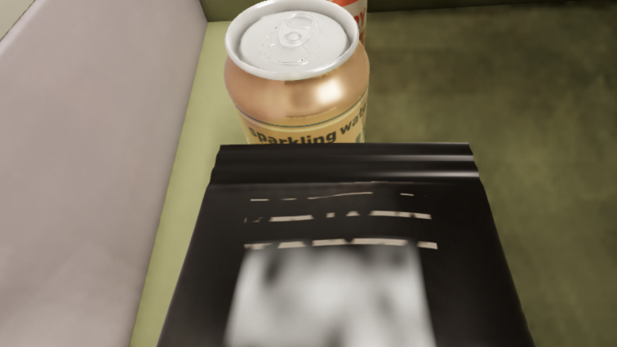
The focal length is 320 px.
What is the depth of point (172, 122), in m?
0.24
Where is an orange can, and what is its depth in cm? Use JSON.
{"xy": [301, 99], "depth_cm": 12.3}
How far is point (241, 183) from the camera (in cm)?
8.0
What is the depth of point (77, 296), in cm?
13.8
